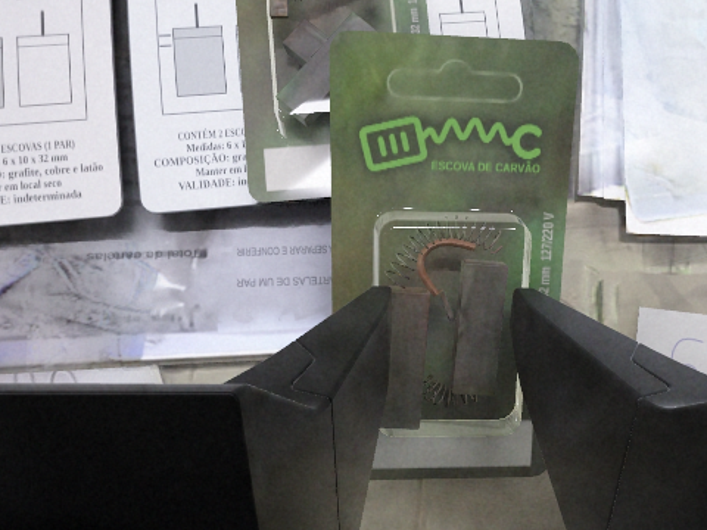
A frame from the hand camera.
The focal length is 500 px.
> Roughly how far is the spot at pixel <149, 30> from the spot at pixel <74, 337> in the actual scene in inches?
approx. 3.6in
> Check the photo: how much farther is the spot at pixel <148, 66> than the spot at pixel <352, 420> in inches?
approx. 3.2in
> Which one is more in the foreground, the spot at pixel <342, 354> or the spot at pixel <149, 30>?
the spot at pixel <342, 354>
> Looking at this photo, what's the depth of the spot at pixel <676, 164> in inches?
approx. 5.7in
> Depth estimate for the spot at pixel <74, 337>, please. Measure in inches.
approx. 6.2in
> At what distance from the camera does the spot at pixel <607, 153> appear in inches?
approx. 5.8in
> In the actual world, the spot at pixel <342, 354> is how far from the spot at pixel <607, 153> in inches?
approx. 4.8in
